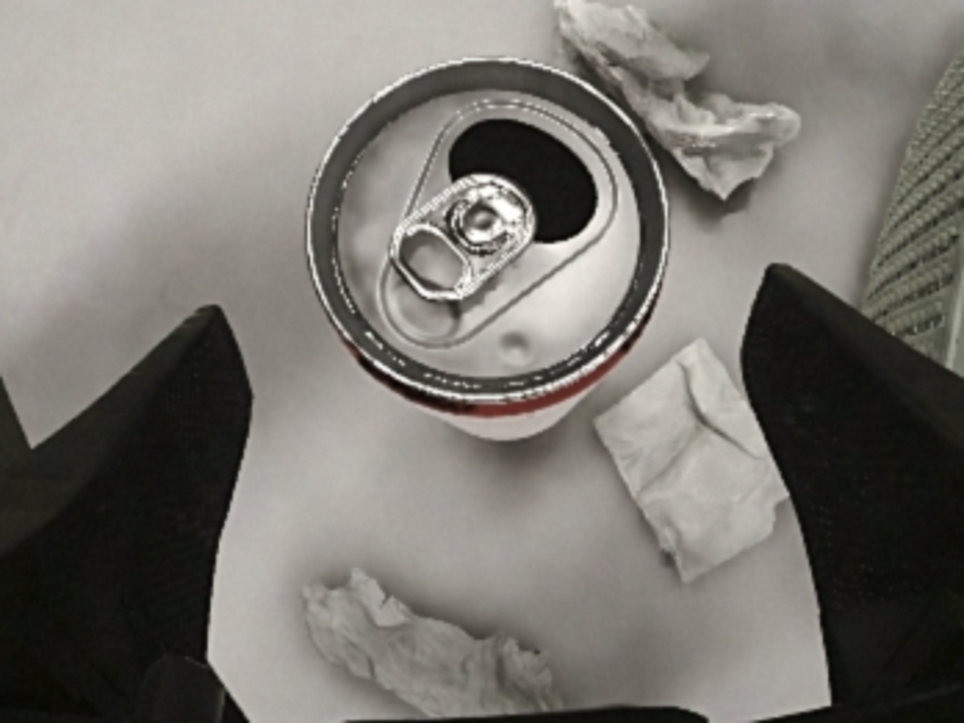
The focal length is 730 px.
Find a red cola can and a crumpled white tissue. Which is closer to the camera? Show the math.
Red cola can: at (455, 253), depth ≈ 10.3 cm
Crumpled white tissue: at (608, 48), depth ≈ 24.1 cm
Depths: 10.3 < 24.1
Closer: red cola can
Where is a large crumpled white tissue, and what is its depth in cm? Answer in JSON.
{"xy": [422, 652], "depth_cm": 21.7}
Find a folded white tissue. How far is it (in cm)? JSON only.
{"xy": [680, 480], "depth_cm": 23.3}
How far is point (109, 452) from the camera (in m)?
0.08
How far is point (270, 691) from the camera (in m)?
0.23
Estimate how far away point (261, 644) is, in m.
0.23
